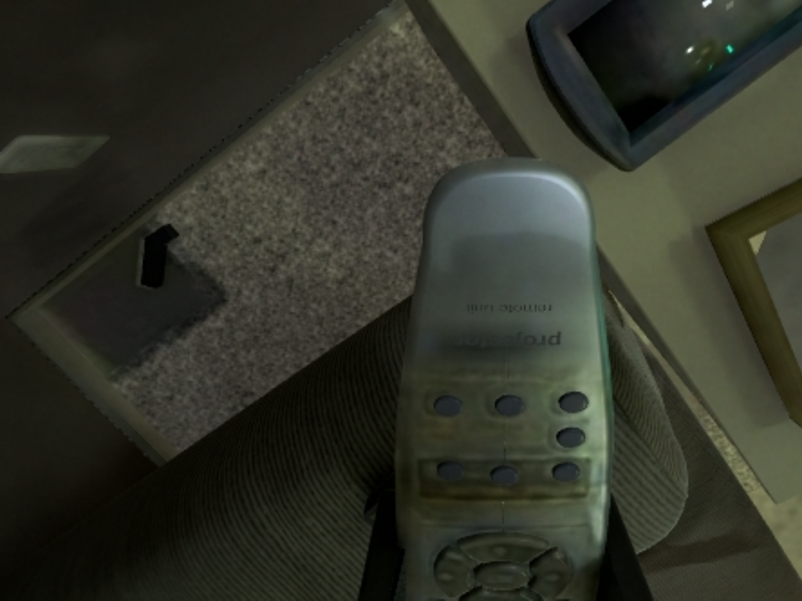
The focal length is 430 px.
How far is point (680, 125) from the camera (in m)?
0.145
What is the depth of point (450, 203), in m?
0.071
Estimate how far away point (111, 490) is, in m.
0.975
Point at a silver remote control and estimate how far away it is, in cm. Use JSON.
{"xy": [463, 455], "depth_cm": 8.5}
